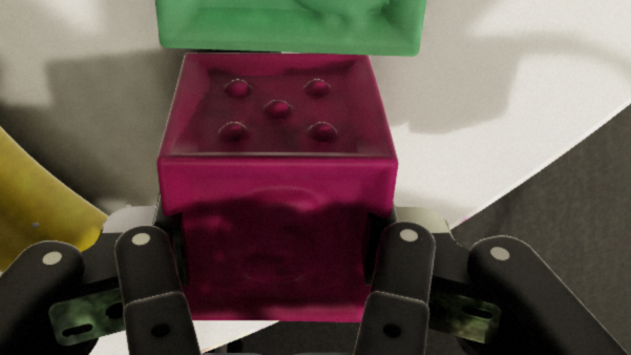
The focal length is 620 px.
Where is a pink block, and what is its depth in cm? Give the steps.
Pixel: (307, 181)
Opposite edges: (159, 185), (394, 188)
Apparent size = √((394 - 159)² + (188 - 185)²) = 235 px
Real size ≈ 5.4 cm
Depth = focal length × real size / apparent size = 620 × 5.4 / 235 = 14.2 cm
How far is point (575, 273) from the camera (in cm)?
129.7
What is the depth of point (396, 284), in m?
0.125
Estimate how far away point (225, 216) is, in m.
0.151
